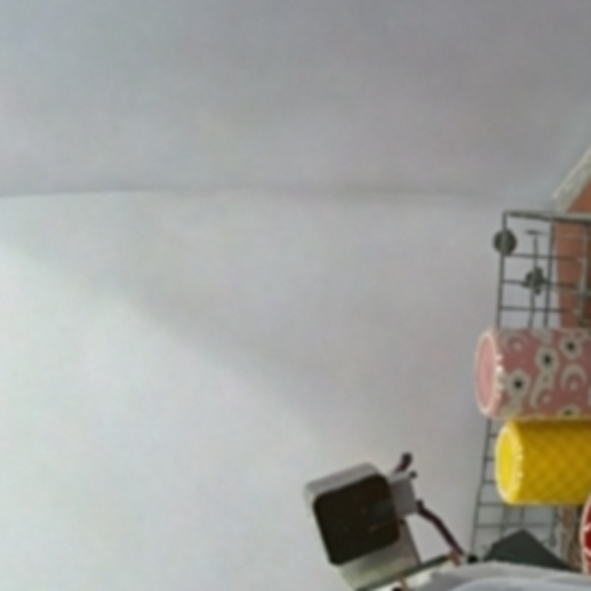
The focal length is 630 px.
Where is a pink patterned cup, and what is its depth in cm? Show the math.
Position in the image: (518, 381)
Edges: (547, 328), (547, 418)
Apparent size = 418 - 328 = 90 px
True size ≈ 8.2 cm
Distance from the camera = focal length * true size / apparent size = 630 * 8.2 / 90 = 57.4 cm
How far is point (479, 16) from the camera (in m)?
0.461
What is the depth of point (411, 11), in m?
0.464
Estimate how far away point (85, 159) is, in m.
0.738
